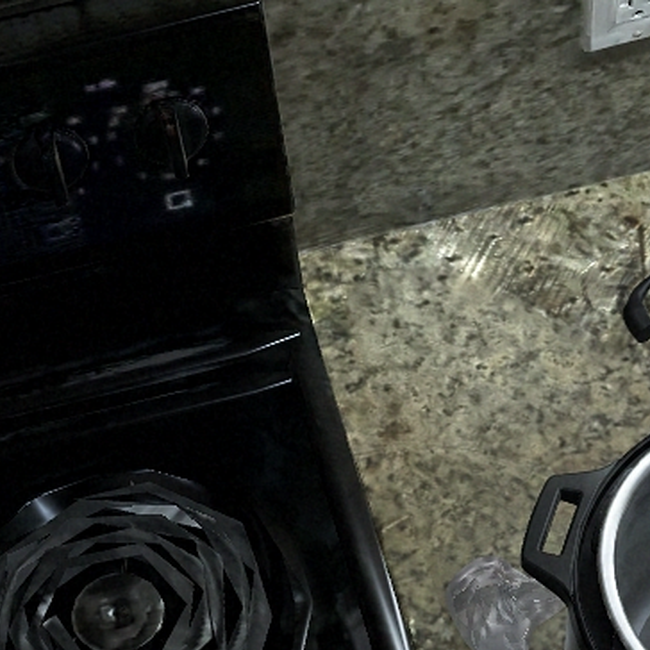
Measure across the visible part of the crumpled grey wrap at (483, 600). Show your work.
Actual size ~ 6.4 cm
Endpoints: (453, 577), (531, 636)
Size in pixels = sqrt((531 - 453)**2 + (636 - 577)**2) = 98 px
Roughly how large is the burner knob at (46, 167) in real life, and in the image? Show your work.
Actual size ~ 4.2 cm
Endpoints: (32, 188), (73, 131)
Size in pixels = sqrt((73 - 32)**2 + (188 - 131)**2) = 70 px
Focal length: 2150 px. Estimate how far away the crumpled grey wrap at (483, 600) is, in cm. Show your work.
Depth = focal length * actual size / size in pixels = 2150 * 6.4 / 98 = 140.4 cm
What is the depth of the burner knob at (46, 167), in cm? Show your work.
Depth = focal length * actual size / size in pixels = 2150 * 4.2 / 70 = 129.0 cm
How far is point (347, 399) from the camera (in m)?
1.466
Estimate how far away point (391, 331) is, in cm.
149.2
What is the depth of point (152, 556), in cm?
134.1
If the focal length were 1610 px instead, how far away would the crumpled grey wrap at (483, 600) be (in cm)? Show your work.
Depth = focal length * actual size / size in pixels = 1610 * 6.4 / 98 = 105.1 cm
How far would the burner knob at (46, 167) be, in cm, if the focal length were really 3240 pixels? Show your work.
Depth = focal length * actual size / size in pixels = 3240 * 4.2 / 70 = 194.4 cm
